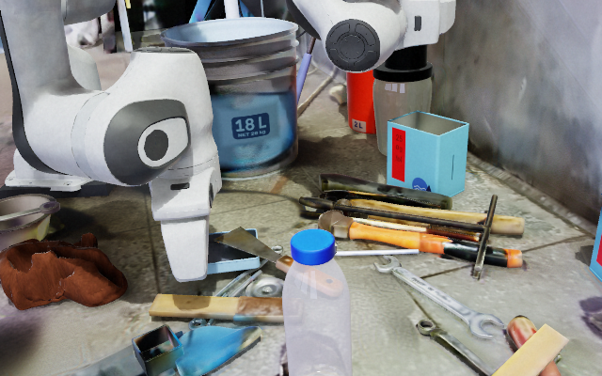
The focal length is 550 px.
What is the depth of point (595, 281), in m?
0.706
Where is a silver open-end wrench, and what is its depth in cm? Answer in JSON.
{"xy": [462, 312], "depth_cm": 65.8}
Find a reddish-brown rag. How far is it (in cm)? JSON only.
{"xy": [51, 282], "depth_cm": 73.5}
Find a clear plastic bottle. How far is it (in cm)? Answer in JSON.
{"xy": [308, 338], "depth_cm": 50.0}
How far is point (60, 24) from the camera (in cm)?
57.7
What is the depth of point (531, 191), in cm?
93.0
